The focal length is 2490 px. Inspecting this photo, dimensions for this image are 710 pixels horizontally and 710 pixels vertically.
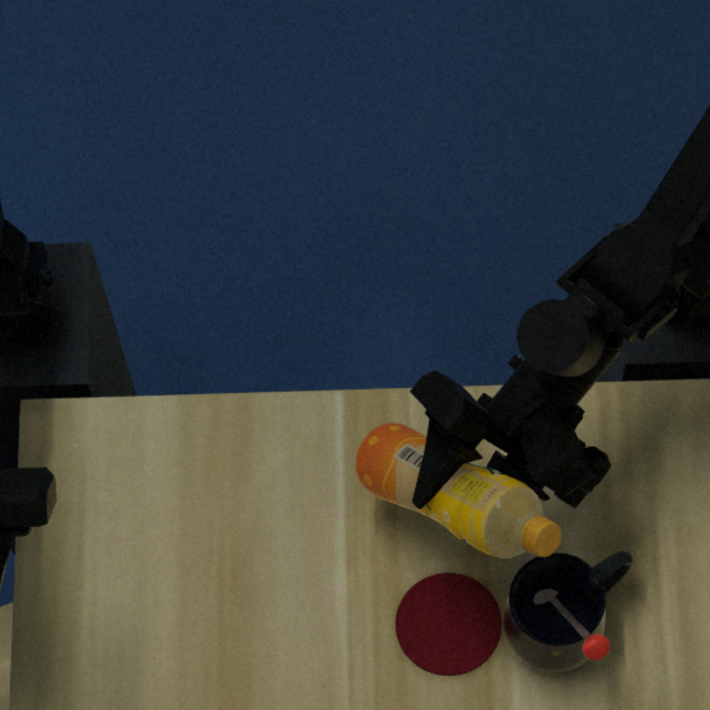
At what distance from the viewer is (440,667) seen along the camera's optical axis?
211.3cm

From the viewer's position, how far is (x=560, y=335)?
1933 mm

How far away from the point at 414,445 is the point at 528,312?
7.50 inches

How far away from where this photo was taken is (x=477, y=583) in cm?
214.1

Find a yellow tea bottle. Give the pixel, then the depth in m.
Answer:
(467, 504), 1.994 m

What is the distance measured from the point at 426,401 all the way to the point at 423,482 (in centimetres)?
8.1

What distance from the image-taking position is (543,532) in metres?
1.96

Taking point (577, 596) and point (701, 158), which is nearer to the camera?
point (701, 158)

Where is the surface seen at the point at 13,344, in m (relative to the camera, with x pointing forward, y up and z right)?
(2.228, 0.010, -0.304)

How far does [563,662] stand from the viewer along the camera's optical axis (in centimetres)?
207.8

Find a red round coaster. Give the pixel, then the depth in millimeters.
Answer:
(439, 635), 2124 millimeters

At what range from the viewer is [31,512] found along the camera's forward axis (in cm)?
180.5

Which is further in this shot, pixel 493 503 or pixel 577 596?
pixel 577 596

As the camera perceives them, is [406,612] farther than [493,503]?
Yes

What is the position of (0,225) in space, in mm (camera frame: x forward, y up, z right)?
(2094, 108, -297)

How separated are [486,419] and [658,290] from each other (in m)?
0.17

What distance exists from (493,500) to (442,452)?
6.9 cm

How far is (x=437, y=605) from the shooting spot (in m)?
2.13

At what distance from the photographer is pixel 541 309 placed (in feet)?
6.37
